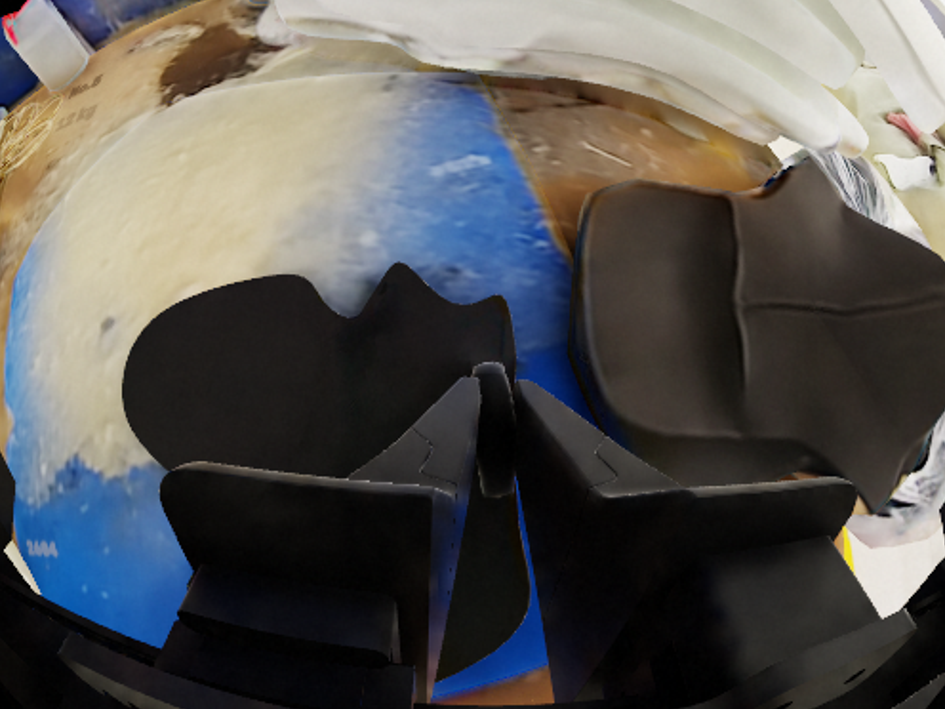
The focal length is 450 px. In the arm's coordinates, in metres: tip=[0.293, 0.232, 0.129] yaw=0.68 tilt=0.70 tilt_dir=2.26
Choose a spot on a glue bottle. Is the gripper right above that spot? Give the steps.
Glue bottle: at (52, 60)
Where the gripper would land: (477, 421)
Error right in the image ≈ -0.338 m
Error up in the image ≈ 0.244 m
Image right, in the arm's axes = (cos(yaw), sin(yaw)) = (cos(0.68), sin(0.68)) = (0.778, 0.629)
Image up, in the arm's axes = (-sin(yaw), cos(yaw)) = (-0.629, 0.778)
Move = error right * image right + error up * image up = -0.338 * (0.778, 0.629) + 0.244 * (-0.629, 0.778) = (-0.416, -0.023) m
Target = tip + move = (0.293, 0.232) + (-0.416, -0.023) = (-0.123, 0.209) m
Length of the move = sqrt((-0.416)^2 + (-0.023)^2) = 0.417 m
Lined up (within 0.02 m)? 0.417 >= 0.02, so no
